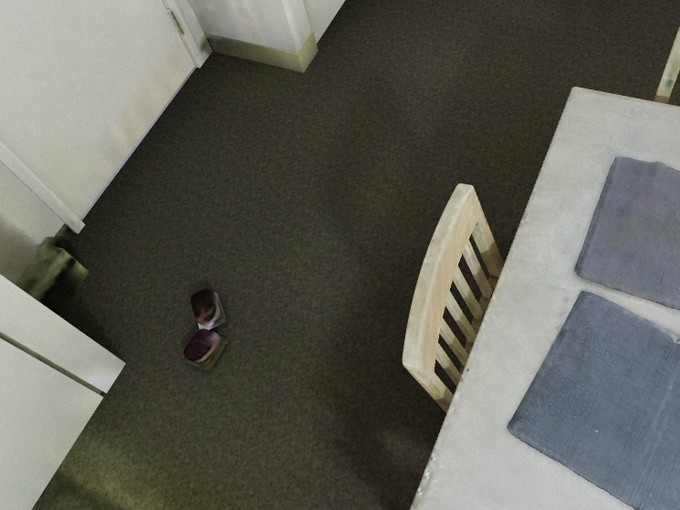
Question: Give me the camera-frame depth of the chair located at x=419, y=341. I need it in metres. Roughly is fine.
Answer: 1.1 metres.

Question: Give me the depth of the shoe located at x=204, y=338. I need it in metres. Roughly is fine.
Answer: 2.1 metres.

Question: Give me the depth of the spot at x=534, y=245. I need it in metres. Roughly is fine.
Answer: 1.3 metres.

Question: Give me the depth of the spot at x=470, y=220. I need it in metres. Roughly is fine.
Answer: 1.3 metres.

